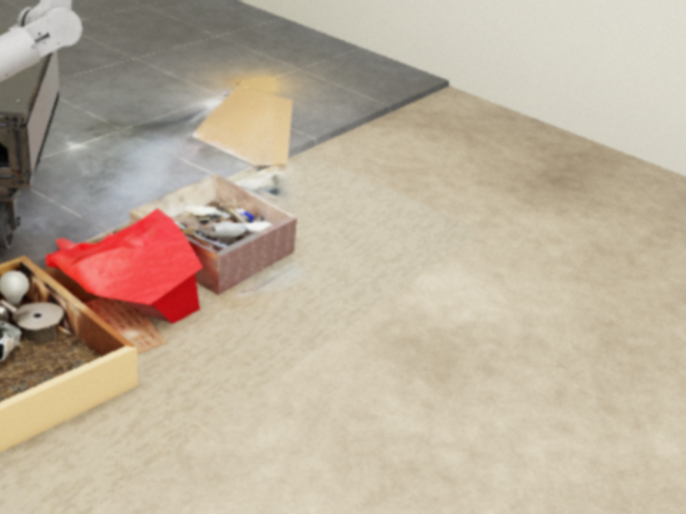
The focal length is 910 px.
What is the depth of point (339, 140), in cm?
305.0
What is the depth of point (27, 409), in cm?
170.6
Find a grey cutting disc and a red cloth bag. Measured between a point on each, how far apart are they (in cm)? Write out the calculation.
Grey cutting disc: at (25, 314), depth ≈ 195.2 cm
Red cloth bag: at (157, 290), depth ≈ 201.1 cm
Offset in the image plane ≈ 27.1 cm
Depth offset = 201.1 - 195.2 = 5.9 cm
Distance = √(offset in the image plane² + depth offset²) = √(27.1² + 5.9²) = 27.7 cm
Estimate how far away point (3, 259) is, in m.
2.179
